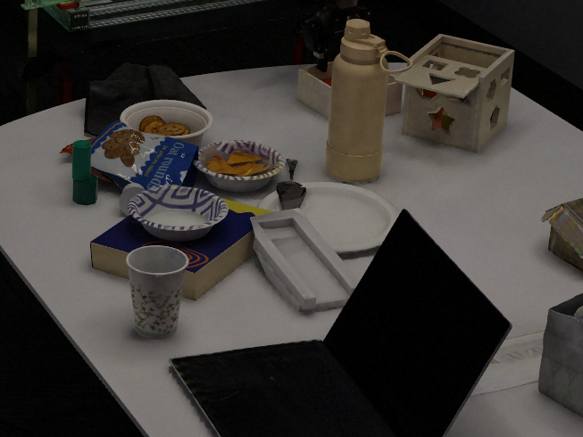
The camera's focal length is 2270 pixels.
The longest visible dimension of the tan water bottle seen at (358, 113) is 0.21 metres.
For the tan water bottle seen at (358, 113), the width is 0.09 metres.
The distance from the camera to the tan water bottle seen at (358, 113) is 3.67 metres.
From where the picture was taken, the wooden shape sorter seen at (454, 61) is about 3.87 metres away.
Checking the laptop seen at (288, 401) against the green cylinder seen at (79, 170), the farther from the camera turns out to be the green cylinder.
